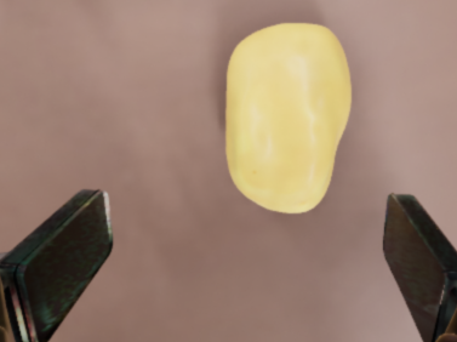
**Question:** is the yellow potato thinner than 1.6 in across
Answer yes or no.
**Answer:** No.

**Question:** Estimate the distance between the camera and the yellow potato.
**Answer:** 5.8 in.

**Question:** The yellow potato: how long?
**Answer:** 3.3 in.

